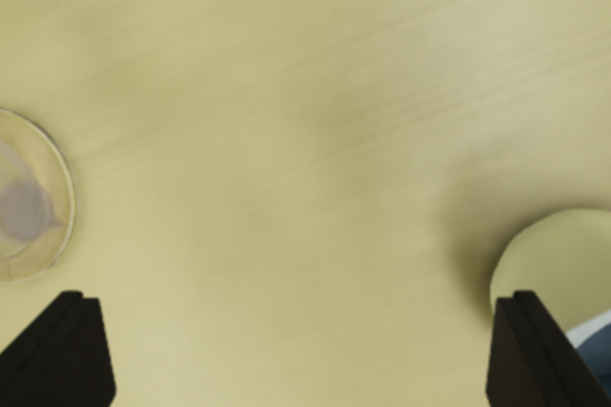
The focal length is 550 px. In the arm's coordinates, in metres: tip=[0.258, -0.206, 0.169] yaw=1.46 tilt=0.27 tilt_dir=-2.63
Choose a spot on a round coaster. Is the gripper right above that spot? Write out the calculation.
Round coaster: pixel (2, 161)
Spot straight below the gripper: (377, 200)
Offset right in the image ≈ -0.186 m
Offset up in the image ≈ 0.015 m
Image right, in the arm's axes = (cos(yaw), sin(yaw)) = (cos(1.46), sin(1.46)) = (0.111, 0.994)
Image up, in the arm's axes = (-sin(yaw), cos(yaw)) = (-0.994, 0.111)
Move = offset right * image right + offset up * image up = -0.186 * (0.111, 0.994) + 0.015 * (-0.994, 0.111) = (-0.036, -0.183) m
New position = tip + move = (0.258, -0.206) + (-0.036, -0.183) = (0.222, -0.389) m
Length of the move = sqrt((-0.036)^2 + (-0.183)^2) = 0.187 m
Lined up (within 0.02 m)? 0.187 >= 0.02, so no
